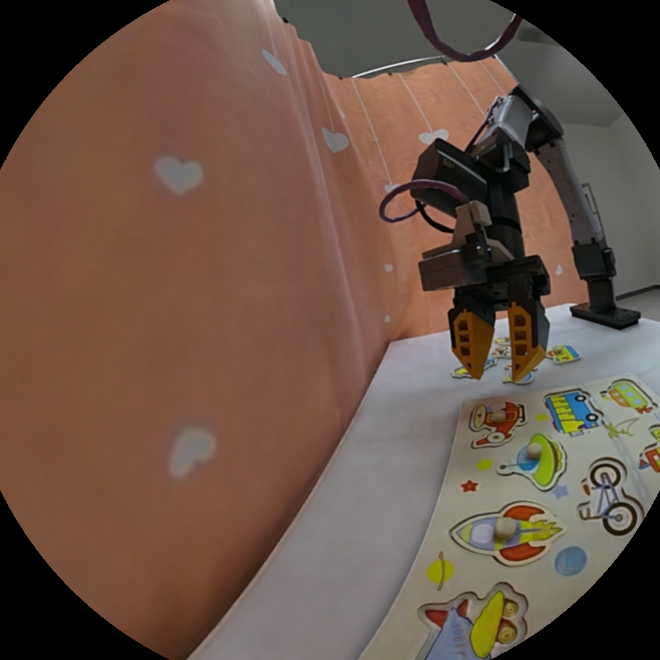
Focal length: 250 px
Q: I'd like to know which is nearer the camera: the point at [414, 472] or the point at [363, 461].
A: The point at [414, 472].
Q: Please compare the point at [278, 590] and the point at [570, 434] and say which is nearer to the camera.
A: The point at [278, 590].
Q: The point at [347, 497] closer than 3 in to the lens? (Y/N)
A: N.
